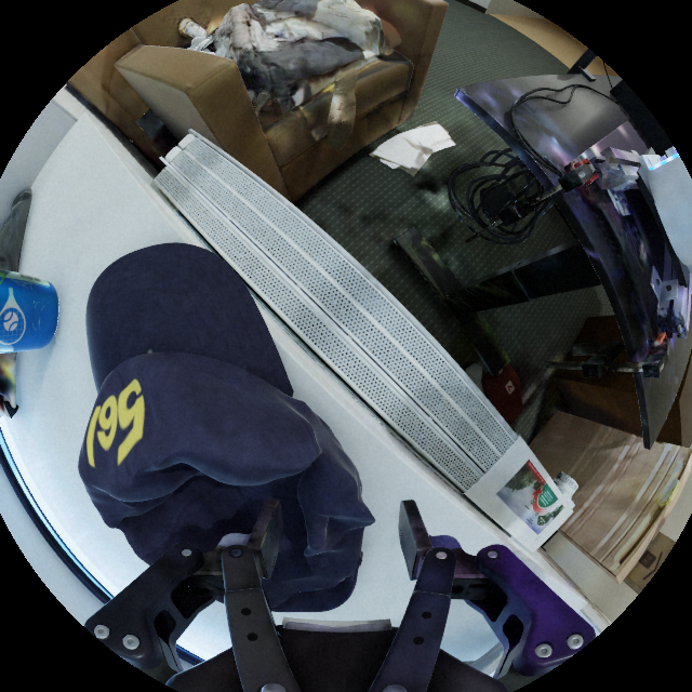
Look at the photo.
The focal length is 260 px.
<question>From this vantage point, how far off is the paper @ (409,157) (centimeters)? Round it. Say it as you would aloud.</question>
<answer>ninety-one centimetres</answer>
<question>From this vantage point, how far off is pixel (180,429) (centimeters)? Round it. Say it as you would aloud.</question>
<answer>eight centimetres</answer>
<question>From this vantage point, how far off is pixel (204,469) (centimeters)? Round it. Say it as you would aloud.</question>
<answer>eight centimetres</answer>
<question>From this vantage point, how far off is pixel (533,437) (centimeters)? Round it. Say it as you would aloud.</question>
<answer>ninety-four centimetres</answer>
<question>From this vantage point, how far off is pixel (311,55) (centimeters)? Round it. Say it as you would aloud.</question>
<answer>thirty-six centimetres</answer>
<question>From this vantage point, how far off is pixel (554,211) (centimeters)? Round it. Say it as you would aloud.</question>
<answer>ninety-two centimetres</answer>
